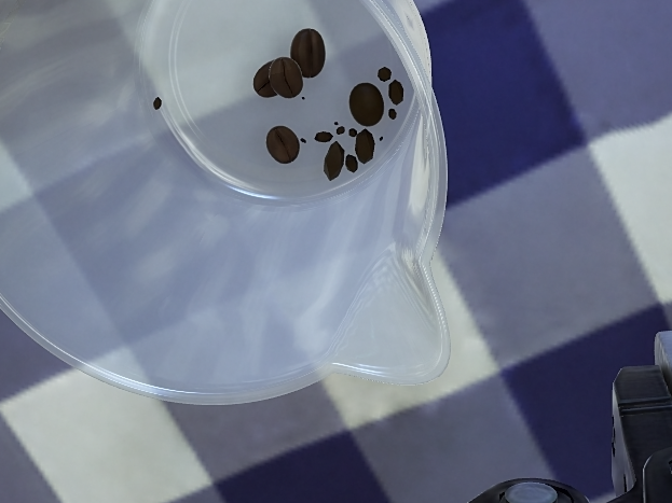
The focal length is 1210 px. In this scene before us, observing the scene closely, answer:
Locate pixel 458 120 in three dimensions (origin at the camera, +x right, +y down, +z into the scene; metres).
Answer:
(0.028, -0.030, 0.273)

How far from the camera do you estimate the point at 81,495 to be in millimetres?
321

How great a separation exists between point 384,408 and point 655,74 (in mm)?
105

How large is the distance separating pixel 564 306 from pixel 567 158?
37 millimetres

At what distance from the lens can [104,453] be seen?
1.035 ft

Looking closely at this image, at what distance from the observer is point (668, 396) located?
147mm

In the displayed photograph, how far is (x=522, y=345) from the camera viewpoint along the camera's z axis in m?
0.291

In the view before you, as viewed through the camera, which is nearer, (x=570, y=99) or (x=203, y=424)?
(x=570, y=99)

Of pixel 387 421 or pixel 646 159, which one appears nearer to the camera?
pixel 646 159

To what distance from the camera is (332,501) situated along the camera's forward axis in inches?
12.30

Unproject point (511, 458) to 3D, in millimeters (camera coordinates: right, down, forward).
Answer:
(44, 52, 302)

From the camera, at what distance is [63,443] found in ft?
1.036

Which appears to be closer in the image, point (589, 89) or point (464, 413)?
point (589, 89)

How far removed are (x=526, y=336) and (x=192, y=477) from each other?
0.095 metres

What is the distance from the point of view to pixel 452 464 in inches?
11.98

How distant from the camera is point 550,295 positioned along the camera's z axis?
0.936 feet
